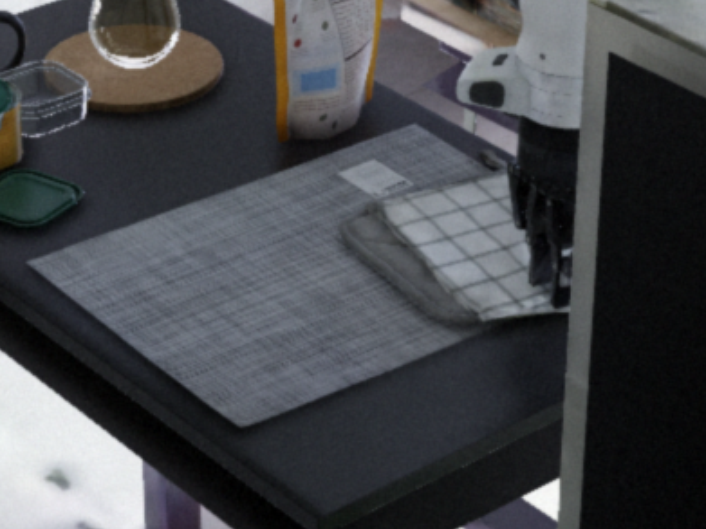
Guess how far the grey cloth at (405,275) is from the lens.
7.4 ft

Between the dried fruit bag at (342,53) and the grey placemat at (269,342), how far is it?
1.3 ft

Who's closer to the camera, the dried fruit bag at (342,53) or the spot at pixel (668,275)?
the spot at pixel (668,275)

